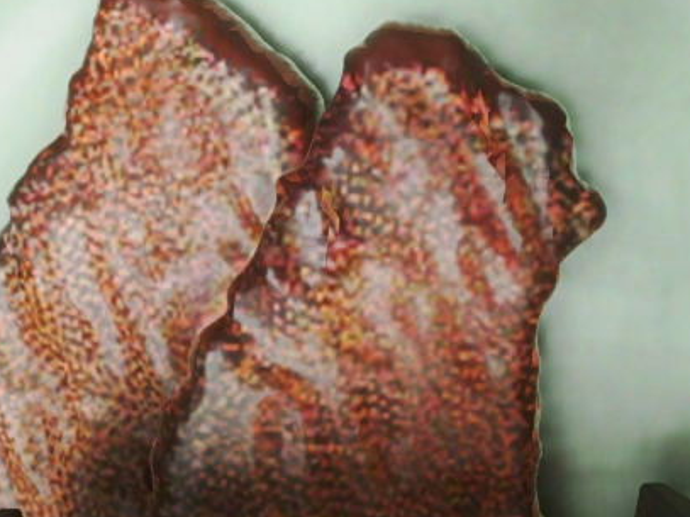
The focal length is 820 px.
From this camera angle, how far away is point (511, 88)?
0.355ft

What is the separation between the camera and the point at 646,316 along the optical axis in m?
0.120

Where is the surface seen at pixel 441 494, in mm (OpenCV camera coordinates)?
(13, 32, 114)

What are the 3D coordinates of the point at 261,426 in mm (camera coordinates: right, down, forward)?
(-11, 22, 109)

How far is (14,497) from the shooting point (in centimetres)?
12.6

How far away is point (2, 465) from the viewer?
12.6 centimetres

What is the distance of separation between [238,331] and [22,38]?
0.206ft

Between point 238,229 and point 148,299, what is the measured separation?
0.017 meters

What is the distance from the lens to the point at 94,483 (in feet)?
0.403

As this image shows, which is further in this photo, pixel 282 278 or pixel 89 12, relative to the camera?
pixel 89 12

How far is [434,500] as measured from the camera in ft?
0.373

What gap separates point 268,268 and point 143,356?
0.028m

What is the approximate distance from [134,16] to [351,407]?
0.206 ft

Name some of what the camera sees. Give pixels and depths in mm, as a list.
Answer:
- brown meat slice (306, 439): 109 mm

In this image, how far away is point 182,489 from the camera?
4.32 inches

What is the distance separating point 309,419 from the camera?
0.109m

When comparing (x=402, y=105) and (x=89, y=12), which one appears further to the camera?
(x=89, y=12)
